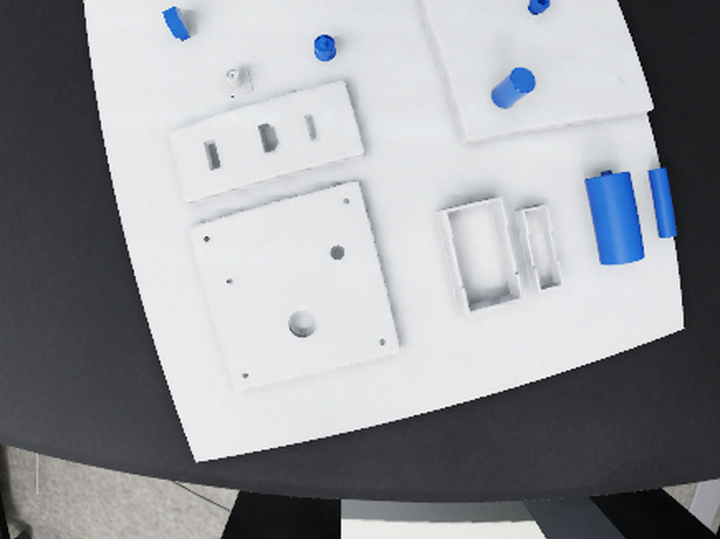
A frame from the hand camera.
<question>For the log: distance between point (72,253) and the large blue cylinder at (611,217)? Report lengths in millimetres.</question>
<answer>~367 millimeters.</answer>
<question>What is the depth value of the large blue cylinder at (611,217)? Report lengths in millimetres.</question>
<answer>~274 millimeters.</answer>
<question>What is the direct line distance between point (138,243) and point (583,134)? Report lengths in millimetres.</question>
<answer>~313 millimeters.</answer>
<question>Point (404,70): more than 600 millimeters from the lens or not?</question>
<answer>No.</answer>
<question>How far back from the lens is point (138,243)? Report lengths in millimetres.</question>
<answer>~292 millimeters.</answer>
